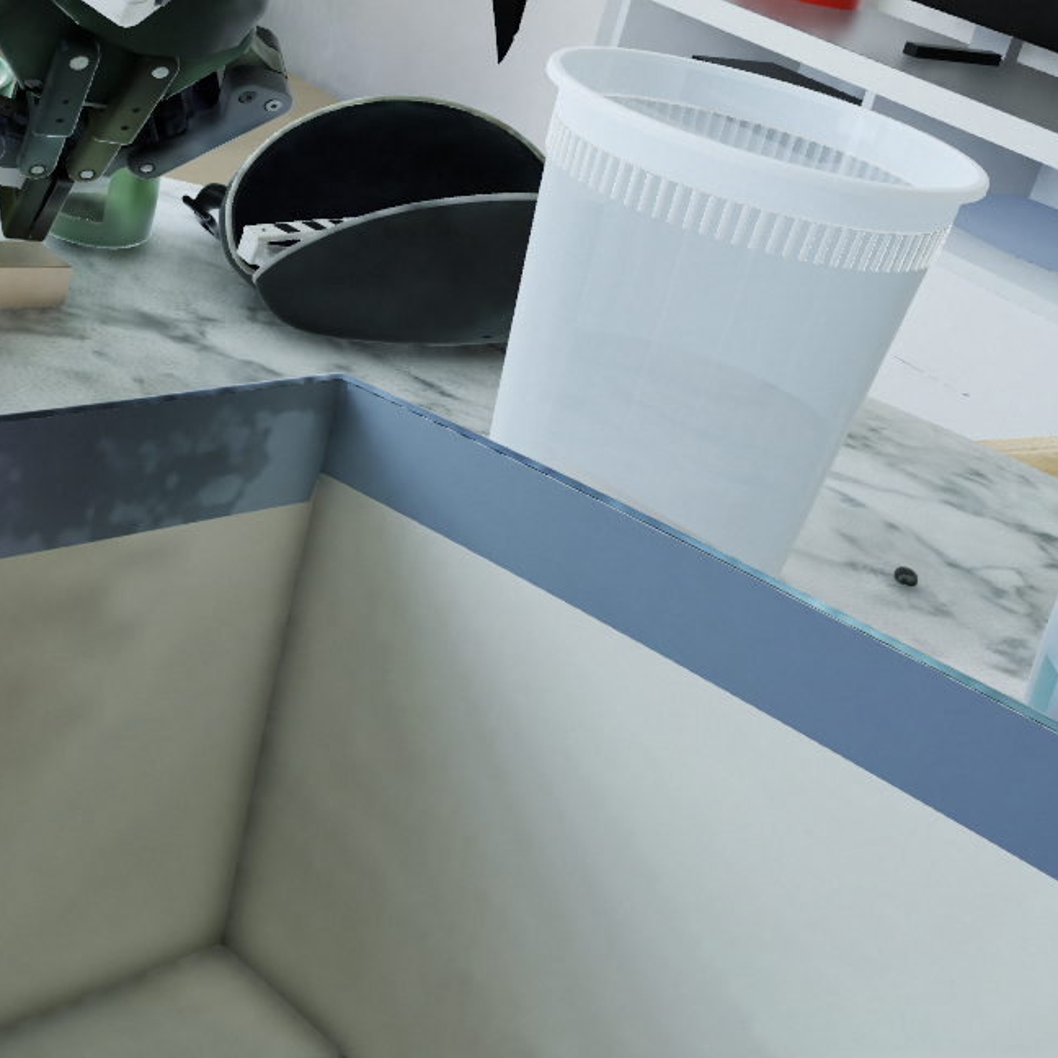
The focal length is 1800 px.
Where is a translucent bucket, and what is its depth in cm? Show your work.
Position in the image: (706, 314)
Opposite edges: (537, 203), (878, 368)
Size in pixels = sqrt((878 - 537)^2 + (368 - 203)^2) = 379 px
Actual size: about 9.7 cm
Distance = focal length * actual size / size in pixels = 1800 * 9.7 / 379 = 46.1 cm
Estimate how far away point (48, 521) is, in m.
0.265
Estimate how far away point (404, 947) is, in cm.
30.0
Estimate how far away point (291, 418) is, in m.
0.288
